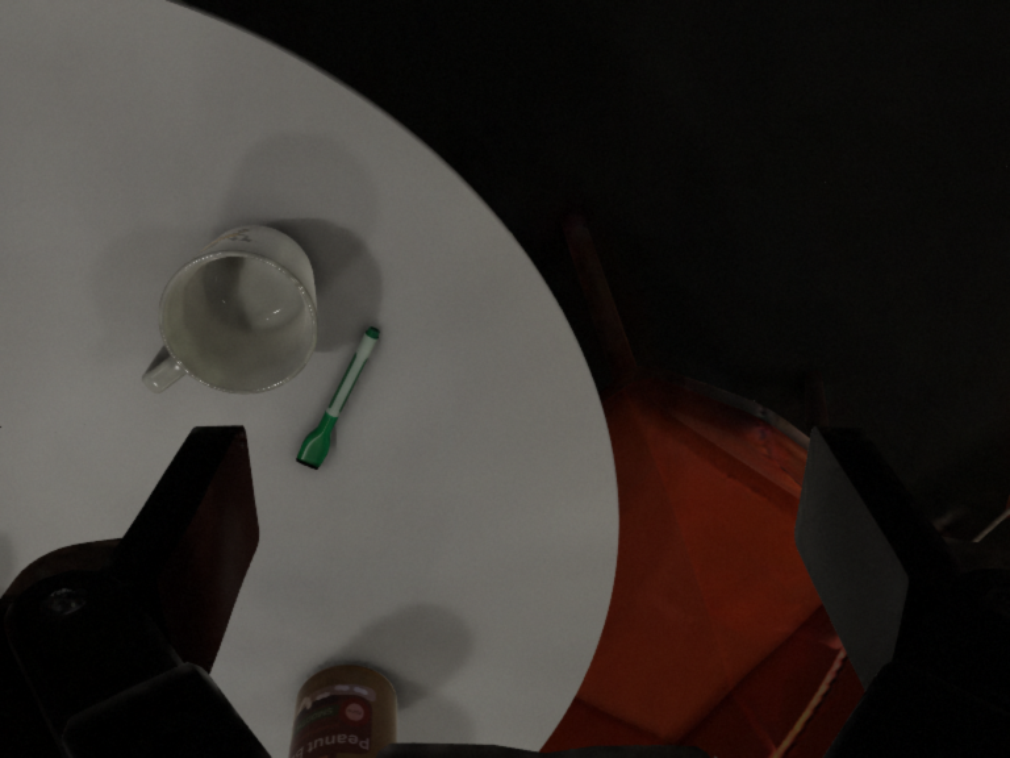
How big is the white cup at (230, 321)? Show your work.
Physical size ≈ 10.7 cm
Opposite edges: (229, 393), (232, 229)
Apparent size = √((232 − 229)² + (393 − 229)²) = 164 px
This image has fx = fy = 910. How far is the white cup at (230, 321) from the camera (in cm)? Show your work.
Distance = focal length × physical size ÷ apparent size = 910 × 10.7 ÷ 164 = 59.4 cm
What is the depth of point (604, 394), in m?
1.08
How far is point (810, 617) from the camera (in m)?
1.23
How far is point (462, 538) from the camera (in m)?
0.74
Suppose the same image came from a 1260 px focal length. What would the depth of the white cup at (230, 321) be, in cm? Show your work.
Distance = focal length × physical size ÷ apparent size = 1260 × 10.7 ÷ 164 = 82.2 cm
